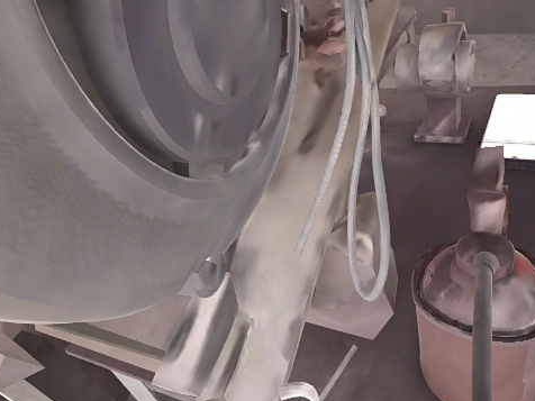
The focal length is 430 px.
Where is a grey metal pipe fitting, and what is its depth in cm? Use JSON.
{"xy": [436, 81], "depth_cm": 44.3}
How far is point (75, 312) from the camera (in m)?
0.116
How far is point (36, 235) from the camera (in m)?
0.093
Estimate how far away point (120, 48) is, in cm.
9.1
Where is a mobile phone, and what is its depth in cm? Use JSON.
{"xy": [516, 122], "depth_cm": 48.4}
